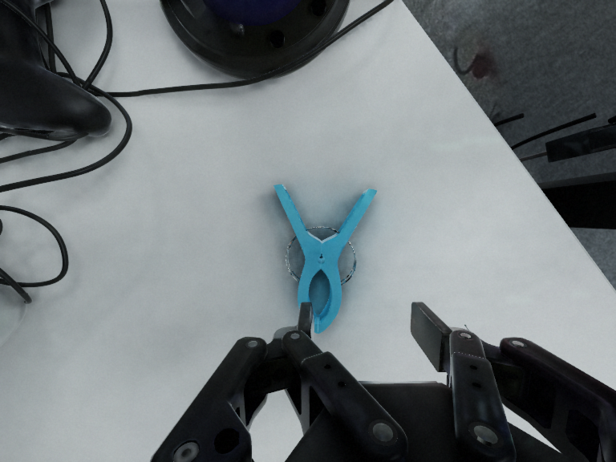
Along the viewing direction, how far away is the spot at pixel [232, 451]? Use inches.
2.5
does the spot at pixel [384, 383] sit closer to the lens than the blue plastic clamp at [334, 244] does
yes
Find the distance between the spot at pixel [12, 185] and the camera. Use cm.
16.0
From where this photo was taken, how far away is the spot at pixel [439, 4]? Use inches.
35.4
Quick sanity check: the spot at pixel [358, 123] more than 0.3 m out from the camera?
no
